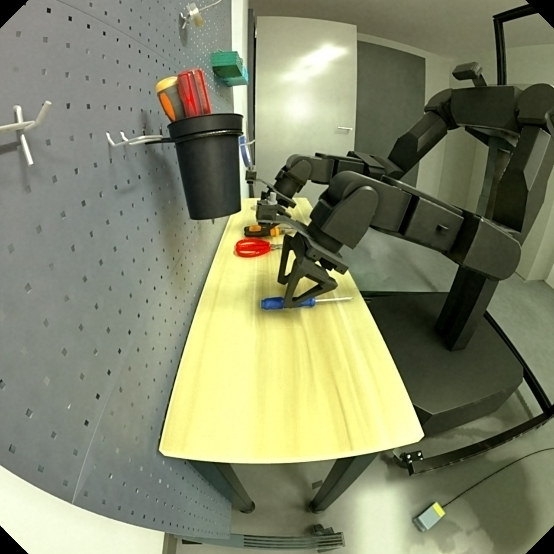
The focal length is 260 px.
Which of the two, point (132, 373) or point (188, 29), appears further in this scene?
point (188, 29)

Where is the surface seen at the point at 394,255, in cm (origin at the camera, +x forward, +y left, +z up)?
(202.7, -99.8, 18.6)

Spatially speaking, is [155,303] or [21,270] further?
[155,303]

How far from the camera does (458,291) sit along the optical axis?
756 mm

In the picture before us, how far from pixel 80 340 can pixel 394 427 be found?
30.0 centimetres

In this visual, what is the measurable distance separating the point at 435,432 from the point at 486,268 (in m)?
0.71

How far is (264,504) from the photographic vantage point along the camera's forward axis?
57.2 cm

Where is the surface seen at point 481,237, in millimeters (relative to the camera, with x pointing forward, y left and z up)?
(299, -310, 60)

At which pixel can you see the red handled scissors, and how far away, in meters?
(265,245), 0.600 meters

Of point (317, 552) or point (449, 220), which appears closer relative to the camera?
point (449, 220)

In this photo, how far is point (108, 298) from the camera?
0.573 ft

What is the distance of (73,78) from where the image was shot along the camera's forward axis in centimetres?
9.8

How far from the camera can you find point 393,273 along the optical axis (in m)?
1.76

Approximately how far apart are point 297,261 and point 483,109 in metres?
0.66

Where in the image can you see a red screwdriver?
(191,95)

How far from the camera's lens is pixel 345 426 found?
0.761 ft

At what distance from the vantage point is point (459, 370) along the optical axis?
70.6cm

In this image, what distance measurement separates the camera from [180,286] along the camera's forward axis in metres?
0.35

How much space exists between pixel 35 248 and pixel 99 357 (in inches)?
3.73
